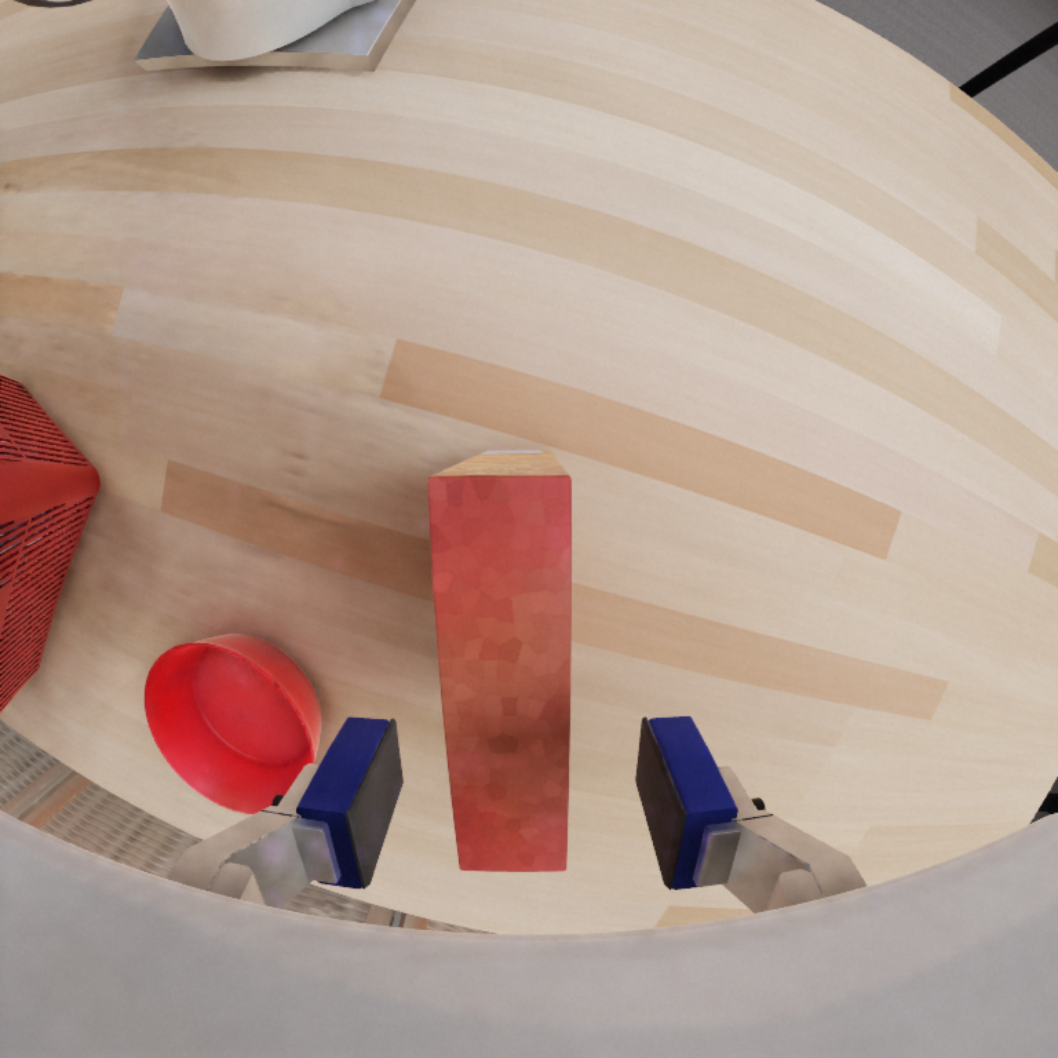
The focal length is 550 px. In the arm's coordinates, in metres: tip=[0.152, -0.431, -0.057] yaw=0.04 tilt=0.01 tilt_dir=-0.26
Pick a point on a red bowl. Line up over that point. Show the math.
Red bowl: at (237, 730)
Going straight down, the gripper lands at: (519, 712)
Offset right in the image ~ -0.193 m
Offset up in the image ~ -0.118 m
Image right, in the arm's axes = (cos(yaw), sin(yaw)) = (cos(0.04), sin(0.04)) = (0.999, 0.040)
Image up, in the arm's axes = (-sin(yaw), cos(yaw)) = (-0.040, 0.999)
Move = offset right * image right + offset up * image up = -0.193 * (0.999, 0.040) + (-0.118) * (-0.040, 0.999) = (-0.188, -0.126) m
New position = tip + move = (0.152, -0.431) + (-0.188, -0.126) = (-0.036, -0.557) m
Length of the move = sqrt((-0.188)**2 + (-0.126)**2) = 0.226 m
Lined up already (within 0.02 m)? 0.226 >= 0.02, so no
